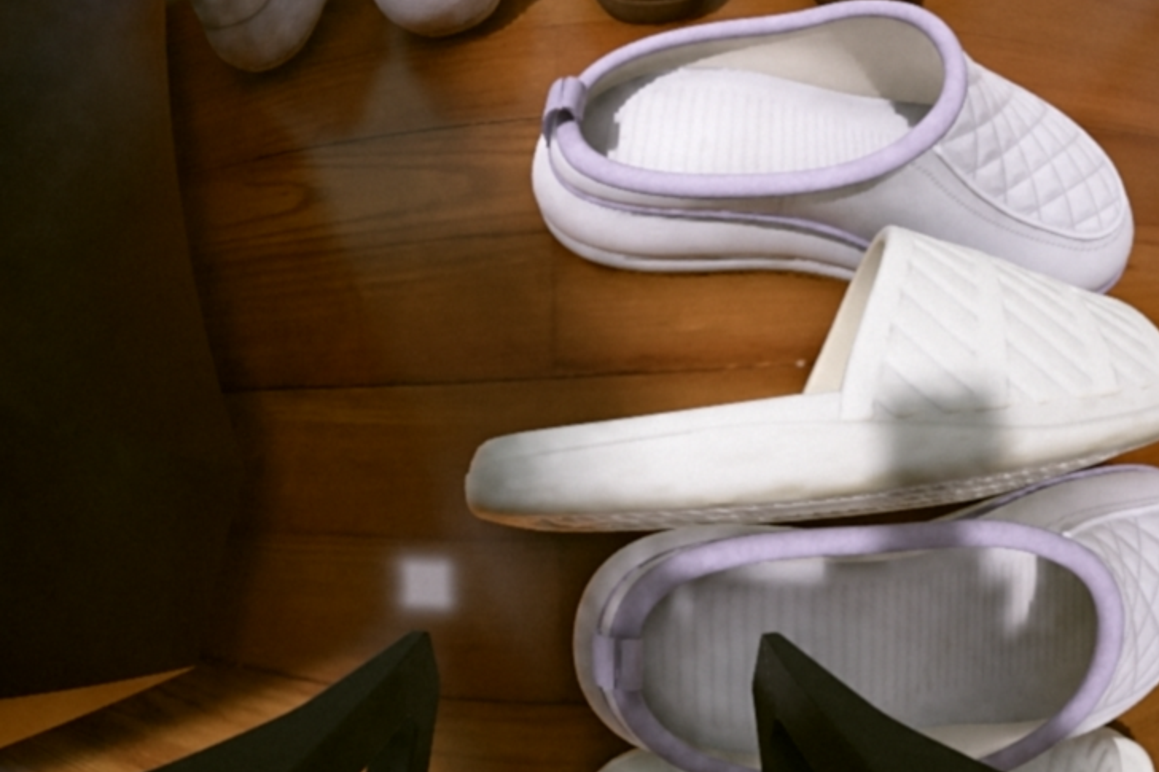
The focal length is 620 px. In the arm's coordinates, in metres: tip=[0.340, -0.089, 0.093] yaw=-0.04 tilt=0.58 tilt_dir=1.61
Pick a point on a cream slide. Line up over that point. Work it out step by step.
Cream slide: pixel (920, 336)
Where the gripper would land: (617, 605)
Gap right in the image ≈ 0.082 m
Gap up in the image ≈ 0.069 m
Image right, in the arm's axes = (cos(yaw), sin(yaw)) = (cos(-0.04), sin(-0.04)) = (0.999, -0.040)
Image up, in the arm's axes = (-sin(yaw), cos(yaw)) = (0.040, 0.999)
Move = gap right × image right + gap up × image up = 0.082 × (0.999, -0.040) + 0.069 × (0.040, 0.999) = (0.085, 0.066) m
Goal = tip + move = (0.340, -0.089) + (0.085, 0.066) = (0.425, -0.023) m
Length of the move = √(0.085² + 0.066²) = 0.108 m
Lined up to begin with (within 0.02 m)? 0.108 ≥ 0.02, so no
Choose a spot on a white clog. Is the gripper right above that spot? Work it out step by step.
White clog: pixel (780, 97)
Where the gripper would land: (617, 605)
Gap right in the image ≈ 0.069 m
Gap up in the image ≈ 0.189 m
Image right, in the arm's axes = (cos(yaw), sin(yaw)) = (cos(-0.04), sin(-0.04)) = (0.999, -0.040)
Image up, in the arm's axes = (-sin(yaw), cos(yaw)) = (0.040, 0.999)
Move = gap right × image right + gap up × image up = 0.069 × (0.999, -0.040) + 0.189 × (0.040, 0.999) = (0.076, 0.186) m
Goal = tip + move = (0.340, -0.089) + (0.076, 0.186) = (0.416, 0.097) m
Length of the move = √(0.076² + 0.186²) = 0.201 m
Lined up (within 0.02 m)? 0.201 ≥ 0.02, so no
